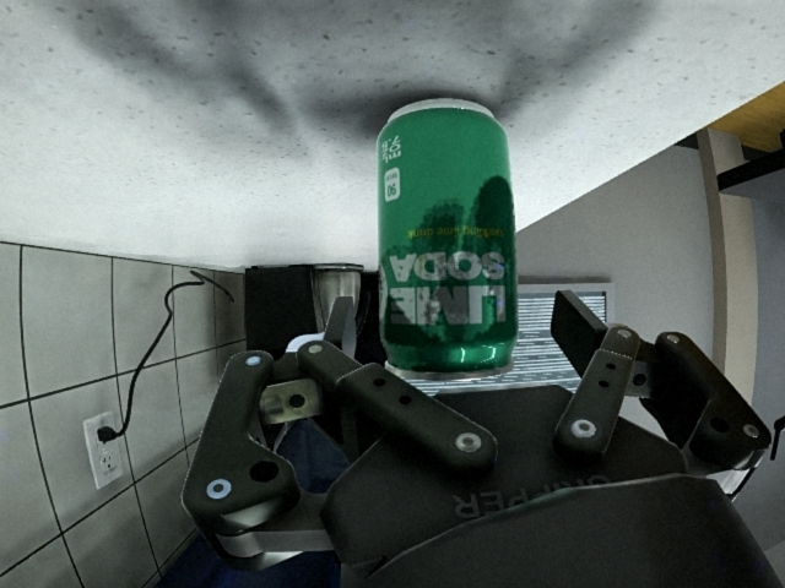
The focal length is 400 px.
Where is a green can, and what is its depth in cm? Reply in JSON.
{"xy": [458, 206], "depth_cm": 13.4}
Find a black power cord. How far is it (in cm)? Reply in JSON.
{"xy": [104, 431], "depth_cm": 47.6}
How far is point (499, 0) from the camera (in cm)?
8.2
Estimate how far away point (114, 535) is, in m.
0.46
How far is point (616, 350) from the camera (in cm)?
10.7
